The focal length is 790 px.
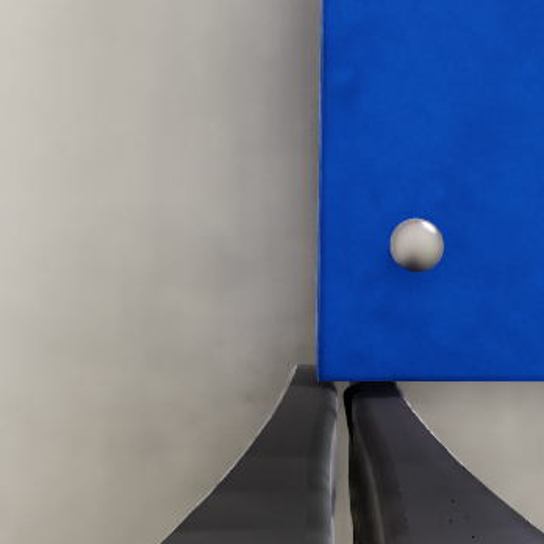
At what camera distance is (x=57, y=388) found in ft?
0.411

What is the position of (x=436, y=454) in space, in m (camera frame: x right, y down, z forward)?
(0.019, 0.020, 0.089)

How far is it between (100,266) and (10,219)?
0.015 meters

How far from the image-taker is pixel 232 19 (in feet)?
0.449

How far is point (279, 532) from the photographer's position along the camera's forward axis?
0.070m

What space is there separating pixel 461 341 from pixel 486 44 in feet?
0.139

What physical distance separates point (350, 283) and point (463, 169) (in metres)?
0.022

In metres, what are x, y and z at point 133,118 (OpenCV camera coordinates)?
(-0.023, -0.026, 0.131)

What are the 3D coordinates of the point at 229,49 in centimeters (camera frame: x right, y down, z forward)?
(-0.8, -3.9, 13.6)

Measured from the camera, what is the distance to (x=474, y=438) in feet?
0.476

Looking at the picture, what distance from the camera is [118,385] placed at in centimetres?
12.8

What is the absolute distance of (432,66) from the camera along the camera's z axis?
10.8cm

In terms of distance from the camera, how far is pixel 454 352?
4.12 inches

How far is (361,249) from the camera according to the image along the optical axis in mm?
106

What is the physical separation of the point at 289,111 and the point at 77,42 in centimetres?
3.7

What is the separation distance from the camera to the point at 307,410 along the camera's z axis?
97 mm
